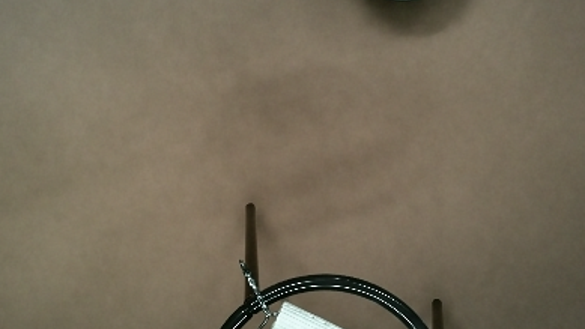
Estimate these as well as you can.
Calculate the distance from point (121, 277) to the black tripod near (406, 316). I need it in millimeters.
182 millimeters.
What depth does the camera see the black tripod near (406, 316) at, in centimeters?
19.1 centimeters.
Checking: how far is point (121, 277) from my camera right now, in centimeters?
32.0 centimeters.
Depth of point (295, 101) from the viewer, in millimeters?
322 millimeters.
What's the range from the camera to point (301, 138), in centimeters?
32.1 centimeters.
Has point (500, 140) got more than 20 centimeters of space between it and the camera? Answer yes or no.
Yes.
